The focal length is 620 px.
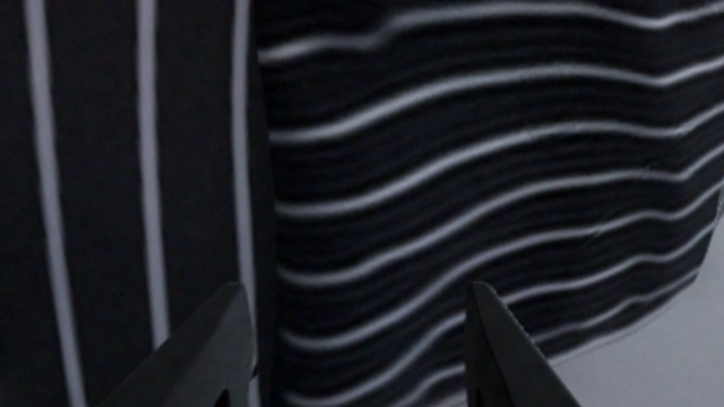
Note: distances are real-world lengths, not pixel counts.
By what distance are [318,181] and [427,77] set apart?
0.104 ft

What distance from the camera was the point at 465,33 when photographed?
0.129 metres

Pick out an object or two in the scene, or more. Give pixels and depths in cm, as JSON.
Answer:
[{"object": "folded striped garment", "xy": [447, 124], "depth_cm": 13.5}]

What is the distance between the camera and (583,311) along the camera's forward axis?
19.1 cm

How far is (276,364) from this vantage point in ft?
0.496

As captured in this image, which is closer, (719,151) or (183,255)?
(183,255)

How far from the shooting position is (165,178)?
0.398 ft

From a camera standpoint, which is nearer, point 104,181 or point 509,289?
point 104,181

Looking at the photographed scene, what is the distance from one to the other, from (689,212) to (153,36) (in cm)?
18.7

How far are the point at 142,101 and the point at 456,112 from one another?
0.212 feet

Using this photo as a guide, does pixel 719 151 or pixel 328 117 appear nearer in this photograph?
pixel 328 117

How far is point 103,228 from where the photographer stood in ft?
0.392

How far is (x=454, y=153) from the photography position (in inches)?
5.45

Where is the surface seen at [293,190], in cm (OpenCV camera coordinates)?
(-1.4, -0.3, 13.0)

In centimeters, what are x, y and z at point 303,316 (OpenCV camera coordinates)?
(-1.3, 2.4, 14.1)

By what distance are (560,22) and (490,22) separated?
2.2cm

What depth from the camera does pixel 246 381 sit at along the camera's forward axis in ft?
0.328

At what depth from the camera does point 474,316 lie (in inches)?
3.50
